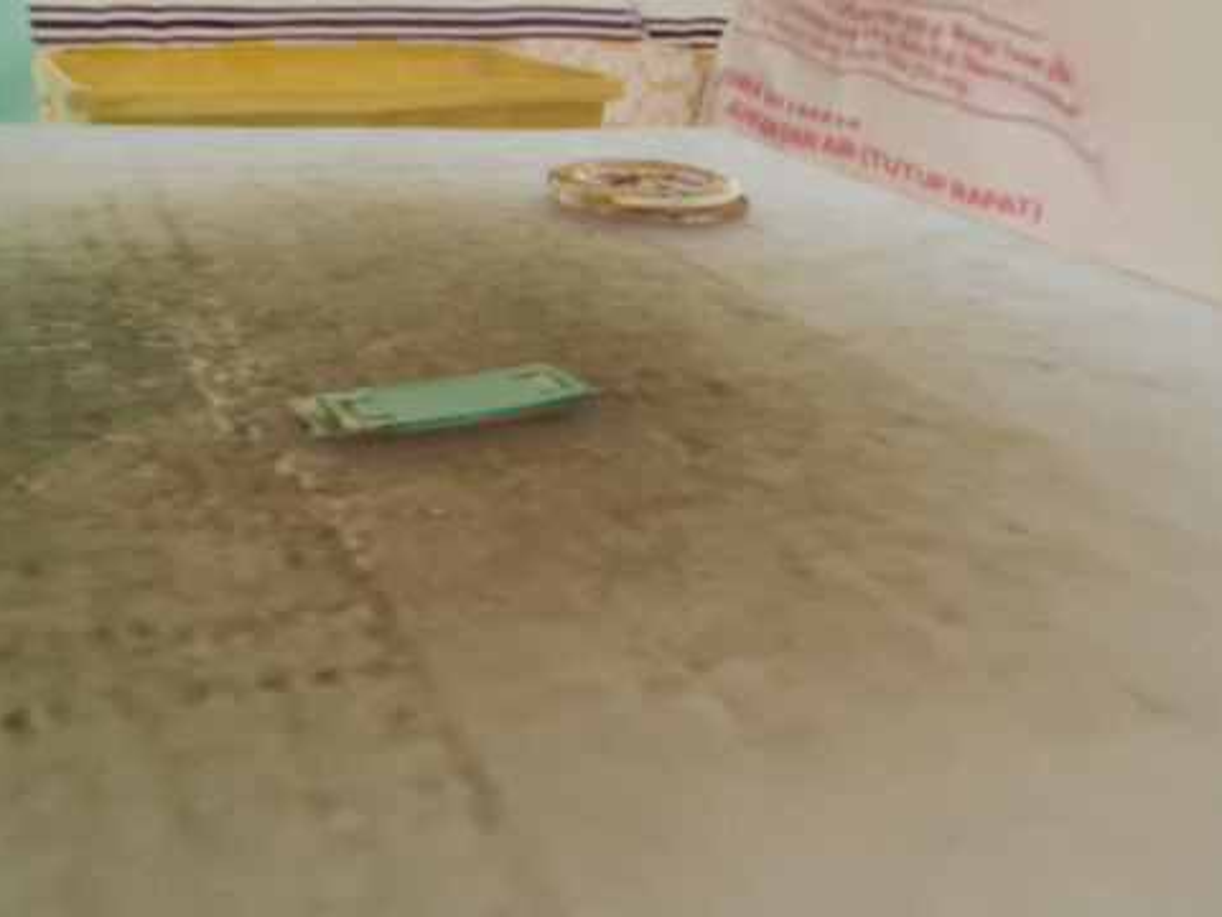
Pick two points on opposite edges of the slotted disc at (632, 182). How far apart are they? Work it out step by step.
Physical size ≈ 3.7 cm
Opposite edges: (547, 182), (735, 182)
Apparent size = 735 − 547 = 188 px
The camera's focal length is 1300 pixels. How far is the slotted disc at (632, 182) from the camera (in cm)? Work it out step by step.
Depth = focal length × physical size ÷ apparent size = 1300 × 3.7 ÷ 188 = 25.6 cm
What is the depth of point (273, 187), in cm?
25.2
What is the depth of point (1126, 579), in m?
0.116
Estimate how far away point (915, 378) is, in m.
0.166
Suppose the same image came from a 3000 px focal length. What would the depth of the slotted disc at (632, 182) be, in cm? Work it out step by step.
Depth = focal length × physical size ÷ apparent size = 3000 × 3.7 ÷ 188 = 59.0 cm
